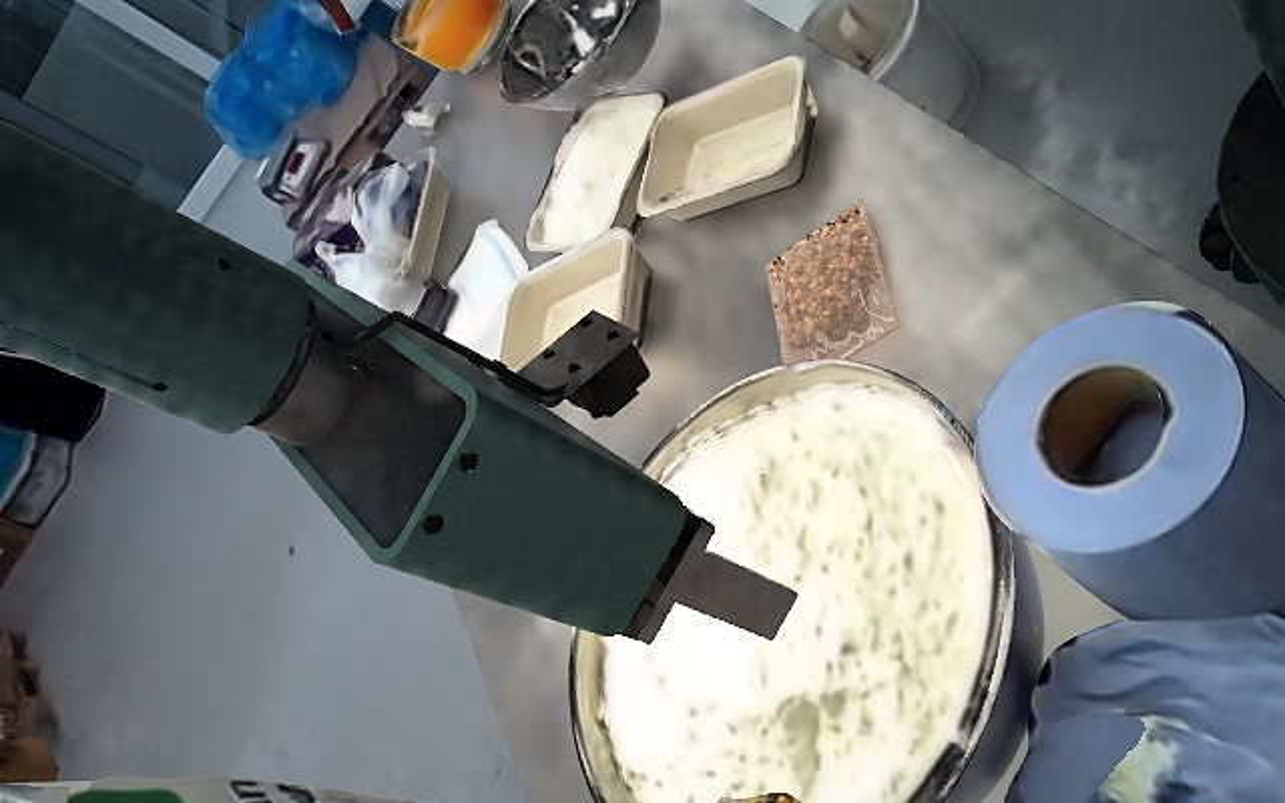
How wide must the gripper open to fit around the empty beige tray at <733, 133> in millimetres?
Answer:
177
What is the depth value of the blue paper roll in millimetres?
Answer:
481
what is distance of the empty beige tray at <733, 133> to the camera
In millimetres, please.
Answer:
1081
